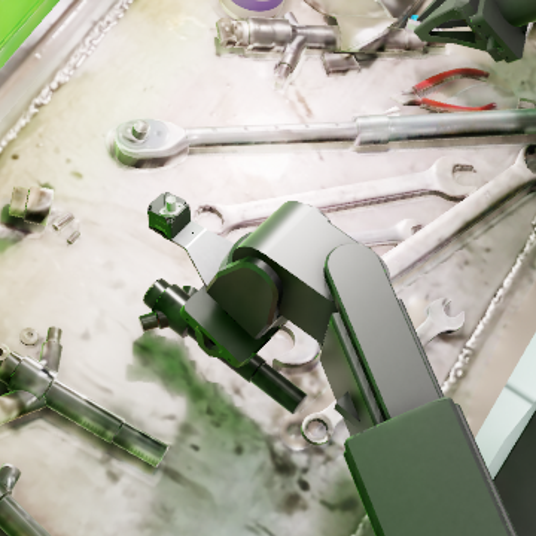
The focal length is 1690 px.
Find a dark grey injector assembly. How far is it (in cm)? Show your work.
Position in the image: (291, 39)
Edge pixels: (276, 18), (282, 83)
Span in the image = √((282 − 276)² + (83 − 18)²) = 65 px
Actual span ≈ 6.4 cm
Depth = focal length × actual span / span in the image = 1690 × 6.4 / 65 = 166.4 cm
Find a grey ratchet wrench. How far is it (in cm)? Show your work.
Position in the image: (164, 151)
Edge pixels: (113, 144), (526, 134)
Span in the image = √((526 − 113)² + (144 − 134)²) = 413 px
Actual span ≈ 40.2 cm
Depth = focal length × actual span / span in the image = 1690 × 40.2 / 413 = 164.5 cm
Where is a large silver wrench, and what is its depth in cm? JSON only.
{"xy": [442, 225], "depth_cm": 156.7}
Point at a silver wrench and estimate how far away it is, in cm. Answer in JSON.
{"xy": [375, 189], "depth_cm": 157.2}
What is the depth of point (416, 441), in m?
1.131
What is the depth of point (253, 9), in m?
1.605
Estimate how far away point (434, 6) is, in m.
1.552
